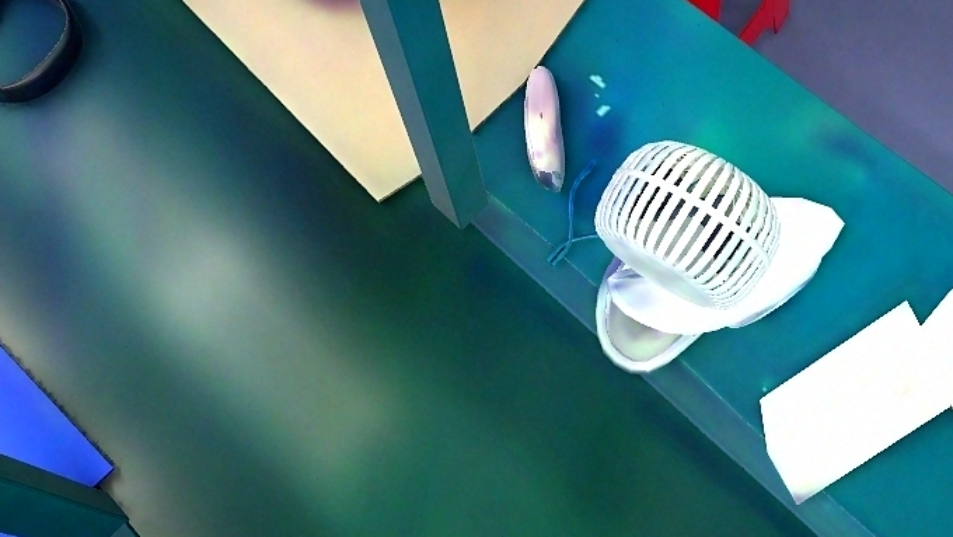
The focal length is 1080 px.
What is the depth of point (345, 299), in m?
1.035
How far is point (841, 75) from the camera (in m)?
1.923
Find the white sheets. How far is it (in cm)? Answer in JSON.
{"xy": [849, 398], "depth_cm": 94.7}
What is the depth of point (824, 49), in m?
1.946
